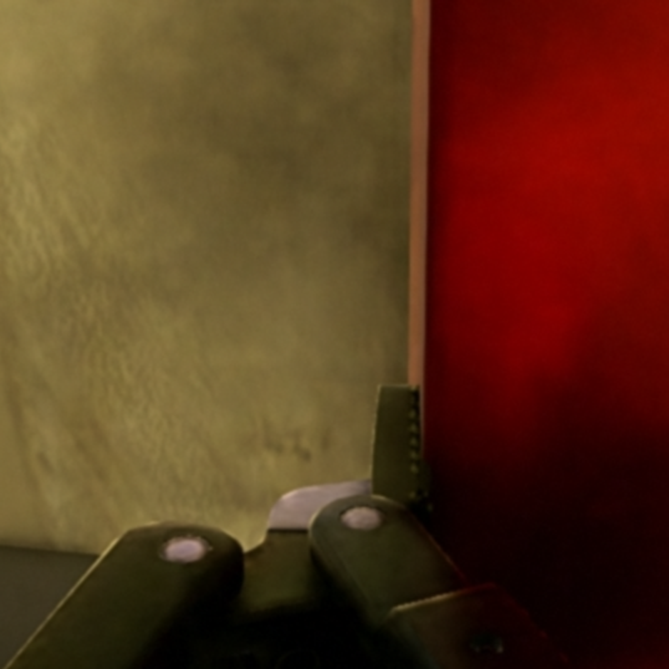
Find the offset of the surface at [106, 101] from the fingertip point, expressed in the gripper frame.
Move the gripper 12.1 centimeters left, 3.0 centimeters up and 17.7 centimeters forward.
